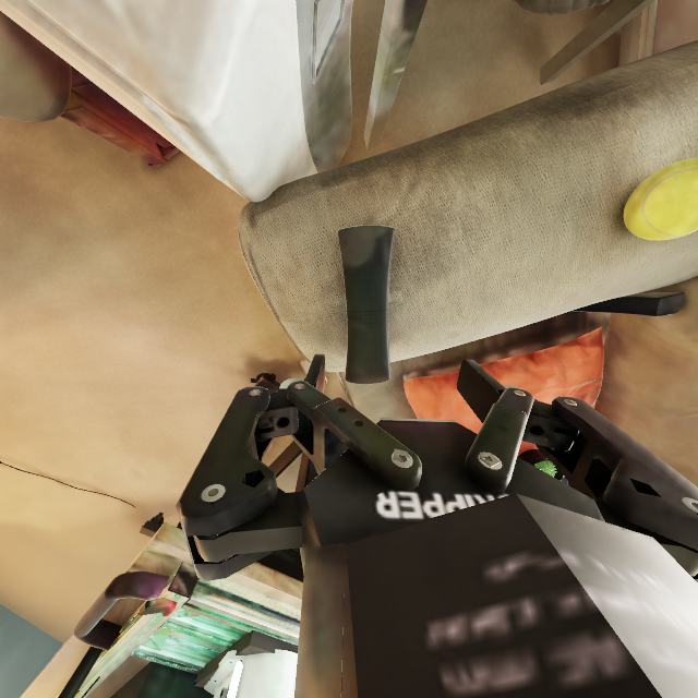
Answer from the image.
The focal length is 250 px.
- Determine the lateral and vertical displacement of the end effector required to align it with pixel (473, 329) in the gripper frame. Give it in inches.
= right 5.4, down 1.2
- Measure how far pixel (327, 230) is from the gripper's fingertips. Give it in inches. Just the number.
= 6.9
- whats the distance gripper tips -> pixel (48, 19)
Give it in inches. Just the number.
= 10.3
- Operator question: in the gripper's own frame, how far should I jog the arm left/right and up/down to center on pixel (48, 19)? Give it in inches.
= left 7.2, up 7.2
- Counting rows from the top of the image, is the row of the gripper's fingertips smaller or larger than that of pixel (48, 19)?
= larger
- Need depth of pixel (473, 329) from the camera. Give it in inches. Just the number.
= 13.1
